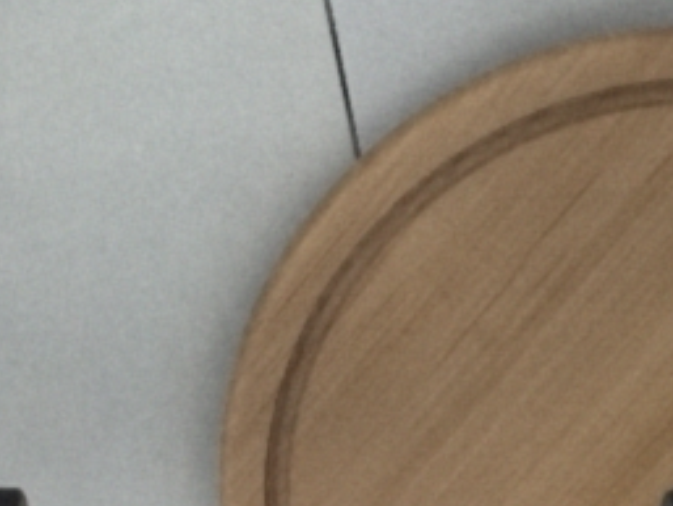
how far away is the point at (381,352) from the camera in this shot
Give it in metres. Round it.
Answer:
0.27m
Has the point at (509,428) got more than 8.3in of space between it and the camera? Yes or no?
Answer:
Yes
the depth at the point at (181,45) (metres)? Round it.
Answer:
0.25m
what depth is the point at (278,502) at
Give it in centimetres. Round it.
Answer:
28cm
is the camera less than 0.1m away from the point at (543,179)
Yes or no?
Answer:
No
